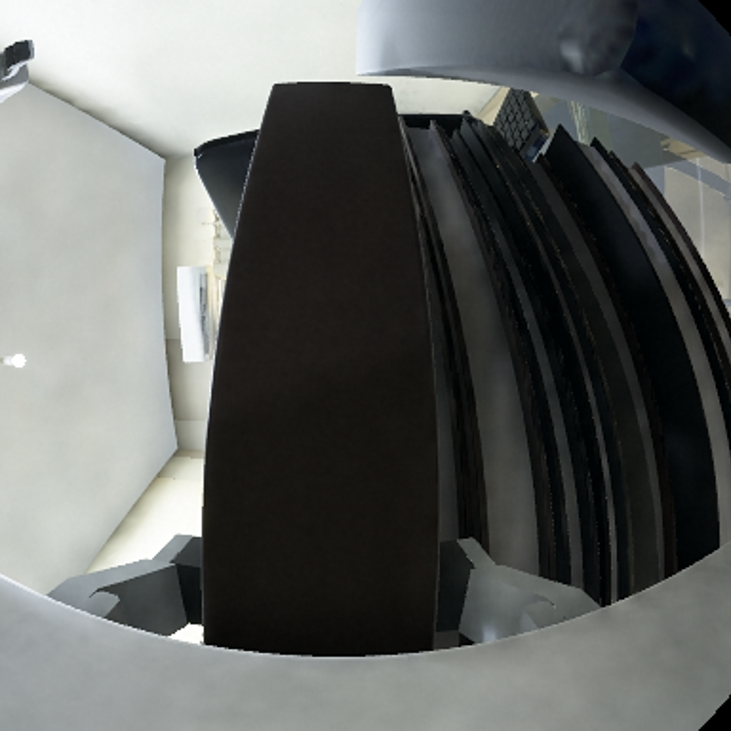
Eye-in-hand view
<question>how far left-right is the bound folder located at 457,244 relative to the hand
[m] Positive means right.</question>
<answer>0.062</answer>
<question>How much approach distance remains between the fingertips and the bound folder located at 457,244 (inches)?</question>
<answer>2.9</answer>
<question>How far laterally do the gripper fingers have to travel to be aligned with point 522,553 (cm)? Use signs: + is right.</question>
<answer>6.5</answer>
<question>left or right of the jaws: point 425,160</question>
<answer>right</answer>
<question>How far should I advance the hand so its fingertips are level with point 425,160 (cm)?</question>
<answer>11.0</answer>
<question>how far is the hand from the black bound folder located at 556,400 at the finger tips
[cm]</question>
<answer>10.2</answer>
